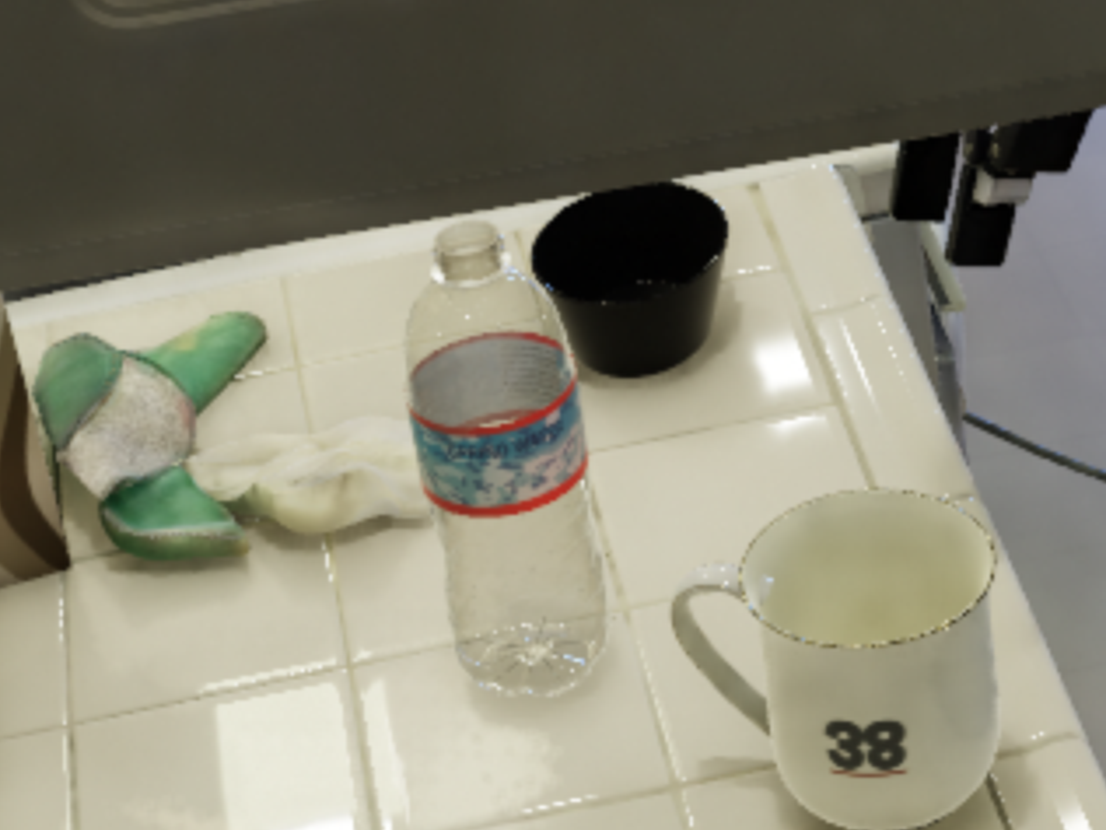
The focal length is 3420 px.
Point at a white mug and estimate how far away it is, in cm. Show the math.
Position in the image: (911, 579)
Opposite edges: (779, 518), (979, 781)
Span in pixels = sqrt((979 - 779)**2 + (781 - 518)**2) = 330 px
Physical span ~ 11.7 cm
Depth = focal length * physical span / span in pixels = 3420 * 11.7 / 330 = 121.3 cm
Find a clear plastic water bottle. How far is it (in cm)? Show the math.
Position in the image: (509, 344)
Opposite edges: (420, 471), (587, 447)
Span in pixels = sqrt((587 - 420)**2 + (471 - 447)**2) = 169 px
Physical span ~ 6.2 cm
Depth = focal length * physical span / span in pixels = 3420 * 6.2 / 169 = 125.5 cm
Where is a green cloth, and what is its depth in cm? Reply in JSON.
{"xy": [96, 383], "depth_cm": 148.2}
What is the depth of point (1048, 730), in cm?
126.4
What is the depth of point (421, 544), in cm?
141.2
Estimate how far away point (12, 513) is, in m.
1.404
